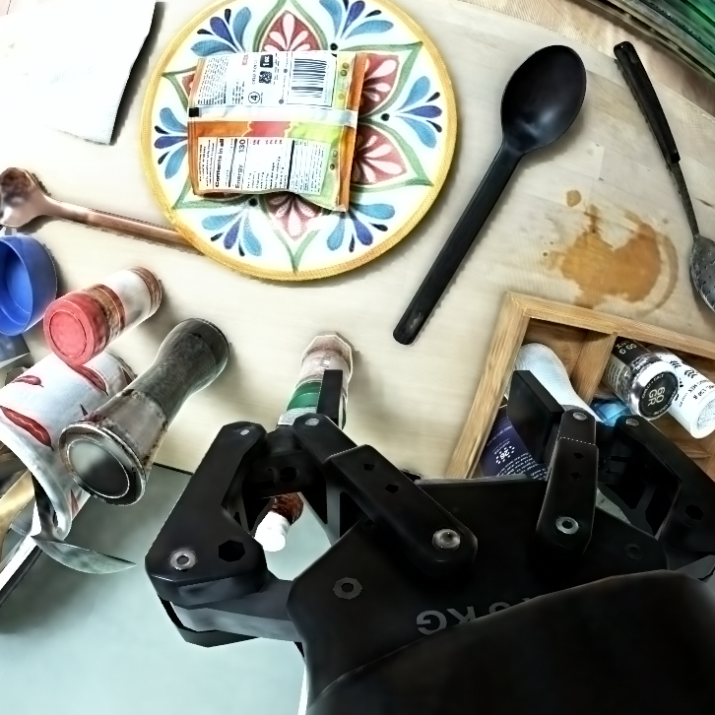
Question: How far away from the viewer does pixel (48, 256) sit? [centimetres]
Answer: Approx. 33.5 cm.

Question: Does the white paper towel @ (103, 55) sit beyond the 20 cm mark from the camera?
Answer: Yes.

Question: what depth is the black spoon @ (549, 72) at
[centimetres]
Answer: Approx. 25.5 cm.

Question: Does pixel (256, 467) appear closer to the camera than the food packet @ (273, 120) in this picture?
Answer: Yes.

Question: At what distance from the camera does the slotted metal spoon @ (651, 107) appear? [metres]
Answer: Approx. 0.257 m.

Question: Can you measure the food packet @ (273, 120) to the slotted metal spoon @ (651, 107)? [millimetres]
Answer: Approx. 341 mm.

